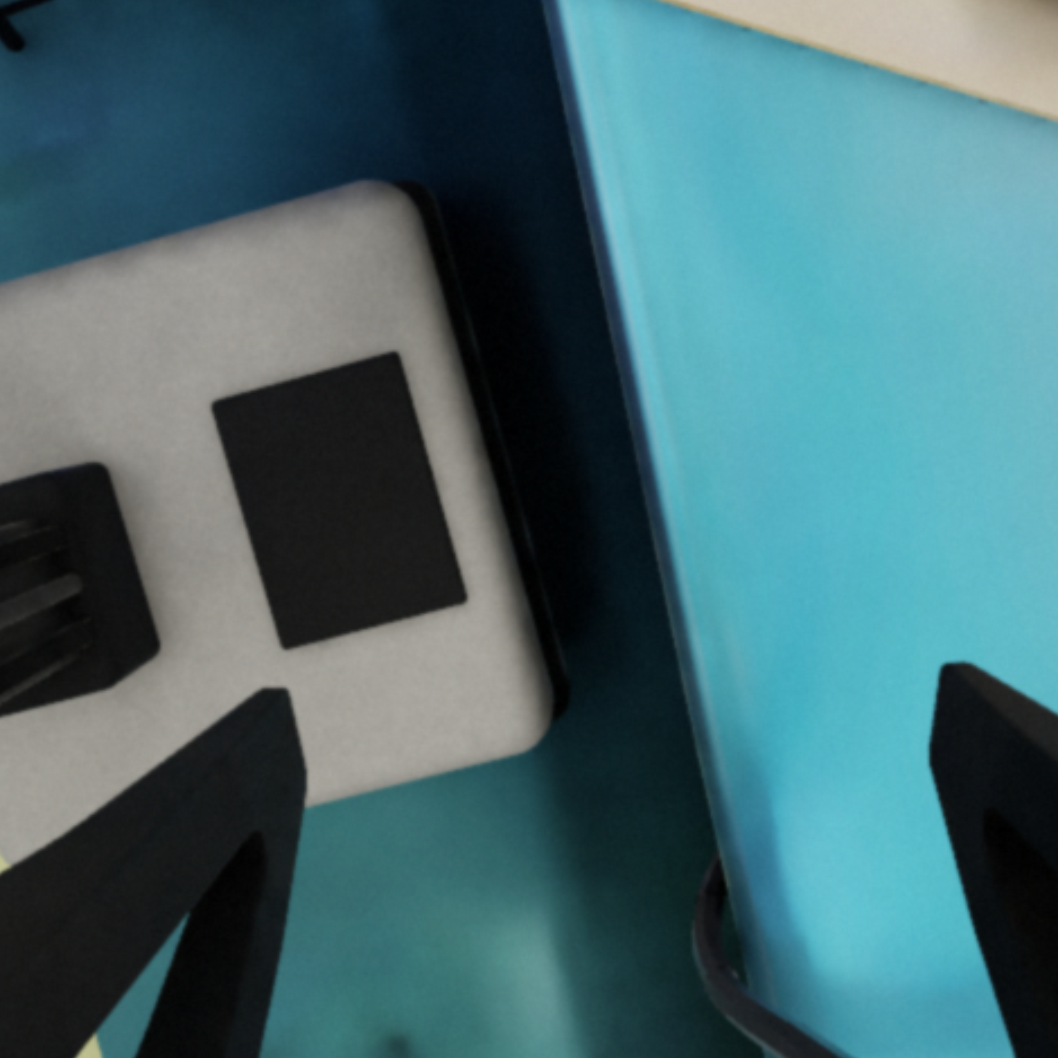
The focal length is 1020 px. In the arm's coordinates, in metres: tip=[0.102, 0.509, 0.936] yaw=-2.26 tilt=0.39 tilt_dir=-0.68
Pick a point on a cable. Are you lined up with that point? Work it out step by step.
Cable: pixel (777, 1034)
Going straight down, the gripper lands at: (593, 395)
Gap right in the picture ≈ 0.027 m
Gap up in the picture ≈ -0.084 m
Picture right, in the arm's axes = (cos(yaw), sin(yaw)) = (cos(-2.26), sin(-2.26)) = (-0.636, -0.772)
Picture up, in the arm's axes = (-sin(yaw), cos(yaw)) = (0.772, -0.636)
Move = gap right × picture right + gap up × picture up = 0.027 × (-0.636, -0.772) + (-0.084) × (0.772, -0.636) = (-0.082, 0.033) m
Goal = tip + move = (0.102, 0.509) + (-0.082, 0.033) = (0.020, 0.542) m
Length of the move = √((-0.082)² + 0.033²) = 0.088 m
Lined up (within 0.02 m)? 0.088 ≥ 0.02, so no
